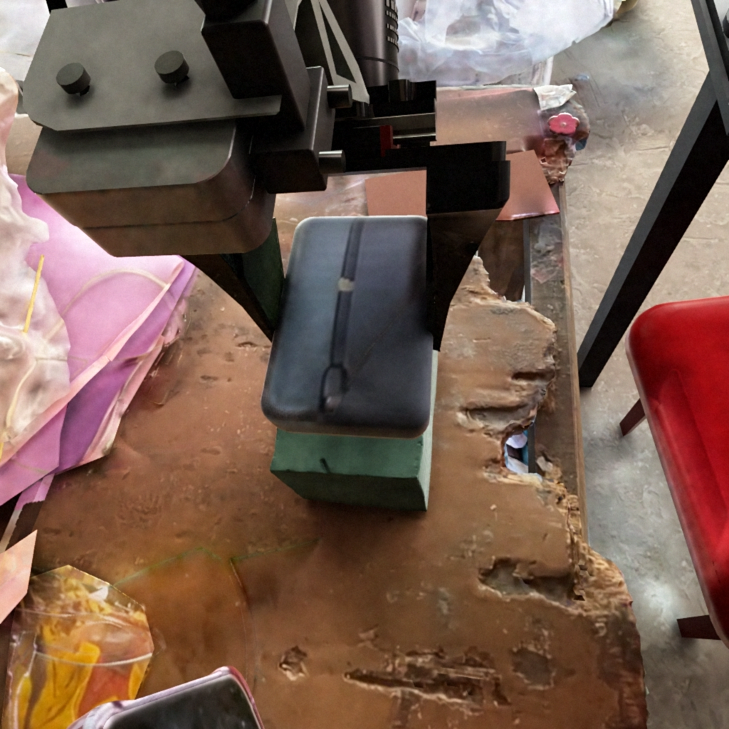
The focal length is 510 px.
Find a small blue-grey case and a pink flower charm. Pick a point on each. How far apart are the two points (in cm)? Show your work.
Small blue-grey case: pixel (369, 268), depth ≈ 24.7 cm
Pink flower charm: pixel (557, 128), depth ≈ 43.2 cm
Gap across the image ≈ 22.0 cm
Depth gap = 43.2 - 24.7 = 18.5 cm
Total distance = √(gap across the image² + depth gap²) = √(22.0² + 18.5²) = 28.7 cm
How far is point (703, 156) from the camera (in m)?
0.544
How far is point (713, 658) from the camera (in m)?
0.842
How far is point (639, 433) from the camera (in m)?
1.020
